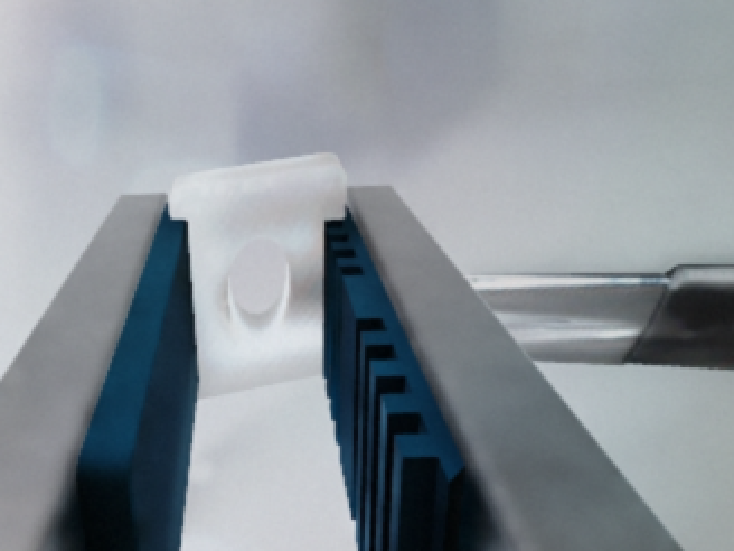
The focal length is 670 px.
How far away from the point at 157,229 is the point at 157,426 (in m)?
0.027

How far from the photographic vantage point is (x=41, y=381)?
1.59 inches

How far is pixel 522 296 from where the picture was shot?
0.477 ft

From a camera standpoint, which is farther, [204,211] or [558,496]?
[204,211]

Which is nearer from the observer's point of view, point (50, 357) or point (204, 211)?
point (50, 357)

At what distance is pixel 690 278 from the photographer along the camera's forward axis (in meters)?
0.148

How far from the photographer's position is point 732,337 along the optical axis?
154mm

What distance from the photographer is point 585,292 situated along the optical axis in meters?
0.147

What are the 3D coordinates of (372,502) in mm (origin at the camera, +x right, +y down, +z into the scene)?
(0, 16, 51)

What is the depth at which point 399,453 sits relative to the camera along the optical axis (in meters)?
0.040

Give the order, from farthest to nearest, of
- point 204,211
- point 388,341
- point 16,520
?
point 204,211, point 388,341, point 16,520

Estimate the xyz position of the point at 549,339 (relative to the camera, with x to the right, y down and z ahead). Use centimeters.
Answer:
(3.6, 1.3, 15.0)

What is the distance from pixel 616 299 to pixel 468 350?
110 mm

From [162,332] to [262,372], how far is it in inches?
1.29

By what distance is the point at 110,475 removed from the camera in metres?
0.035

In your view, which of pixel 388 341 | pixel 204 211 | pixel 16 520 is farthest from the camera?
pixel 204 211

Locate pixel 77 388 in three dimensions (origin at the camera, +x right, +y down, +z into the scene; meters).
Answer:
(-0.018, 0.007, 0.040)

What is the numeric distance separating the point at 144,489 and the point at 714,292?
0.137m

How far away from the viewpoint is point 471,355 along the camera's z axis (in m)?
0.047

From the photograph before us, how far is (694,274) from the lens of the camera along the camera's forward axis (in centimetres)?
14.8

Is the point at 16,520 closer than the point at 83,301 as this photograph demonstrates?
Yes

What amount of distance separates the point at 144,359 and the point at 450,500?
2.1 centimetres
